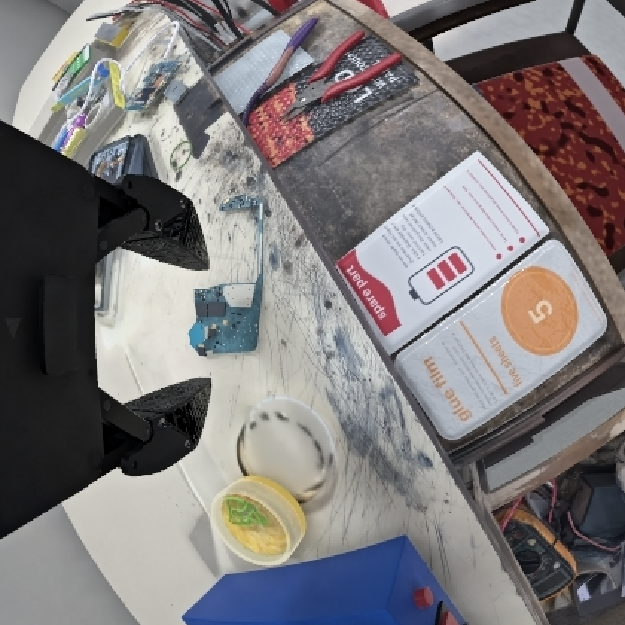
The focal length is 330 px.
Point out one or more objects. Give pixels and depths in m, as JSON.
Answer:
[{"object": "blue circuit board", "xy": [237, 305], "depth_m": 0.217}, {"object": "white orange packet", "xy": [475, 378], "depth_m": 0.231}, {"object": "blue hot plate", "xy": [389, 624], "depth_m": 0.103}, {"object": "white red packet", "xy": [439, 226], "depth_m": 0.244}]

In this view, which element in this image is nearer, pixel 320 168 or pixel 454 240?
pixel 454 240

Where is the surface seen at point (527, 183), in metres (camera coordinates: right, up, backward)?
(0.176, 0.111, -0.220)

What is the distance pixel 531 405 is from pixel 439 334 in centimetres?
10.2

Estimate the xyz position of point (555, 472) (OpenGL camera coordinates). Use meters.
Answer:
(0.199, -0.133, -0.197)

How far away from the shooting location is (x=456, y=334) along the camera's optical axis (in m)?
0.239

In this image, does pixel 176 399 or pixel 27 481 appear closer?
pixel 27 481

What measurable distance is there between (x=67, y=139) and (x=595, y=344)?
0.614m

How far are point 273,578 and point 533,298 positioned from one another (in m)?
0.290

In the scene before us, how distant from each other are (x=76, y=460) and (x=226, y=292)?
16.8 cm

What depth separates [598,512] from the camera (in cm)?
23.3

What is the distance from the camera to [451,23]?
1.262 feet

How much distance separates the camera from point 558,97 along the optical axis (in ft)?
1.299

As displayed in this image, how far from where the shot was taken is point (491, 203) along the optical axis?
0.227 m

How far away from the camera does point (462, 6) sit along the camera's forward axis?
36.0 cm

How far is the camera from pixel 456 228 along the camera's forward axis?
0.783 feet

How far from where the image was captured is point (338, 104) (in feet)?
0.934
